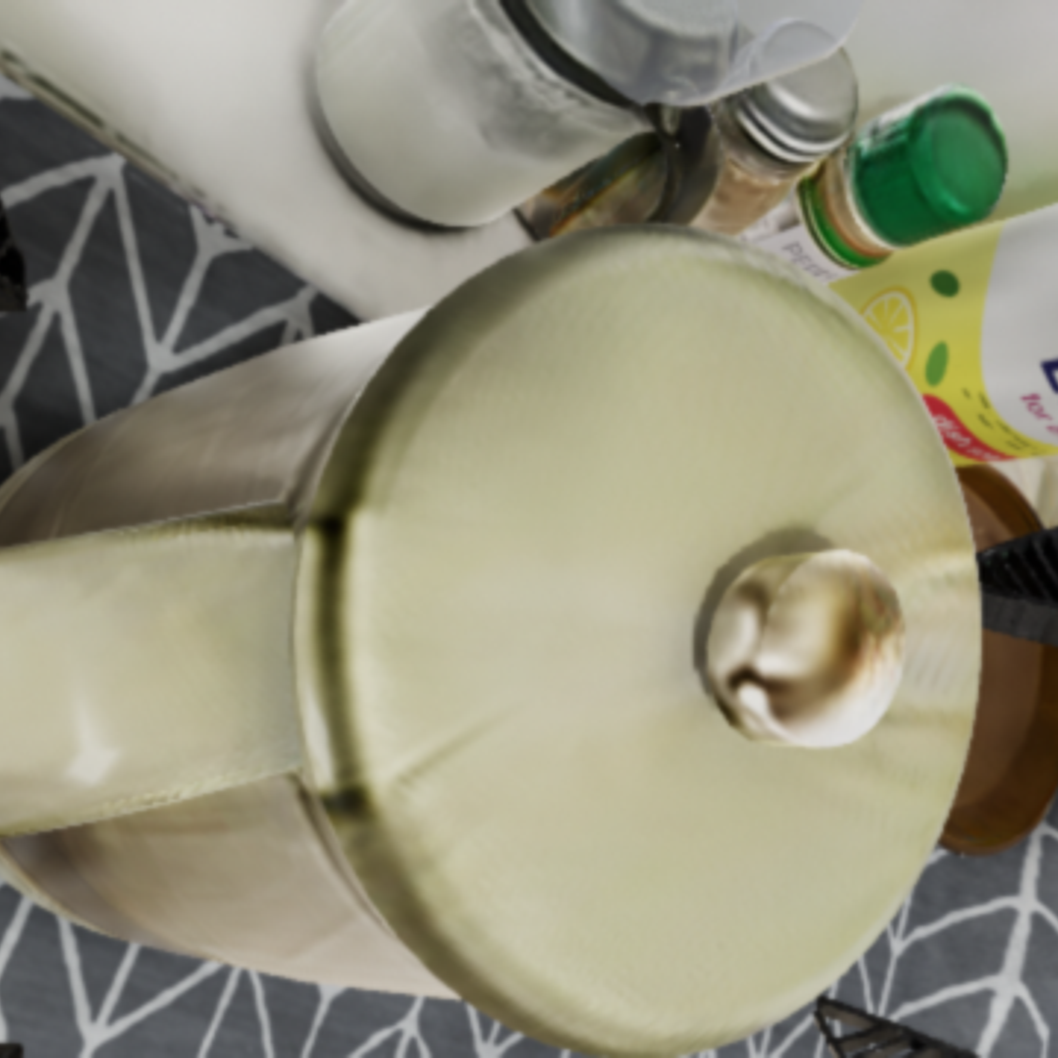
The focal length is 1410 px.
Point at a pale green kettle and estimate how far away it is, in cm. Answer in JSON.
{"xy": [180, 700], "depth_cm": 17.4}
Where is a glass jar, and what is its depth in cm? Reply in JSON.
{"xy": [509, 92], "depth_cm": 34.1}
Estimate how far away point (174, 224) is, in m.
0.346
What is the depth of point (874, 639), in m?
0.201
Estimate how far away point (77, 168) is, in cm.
33.2
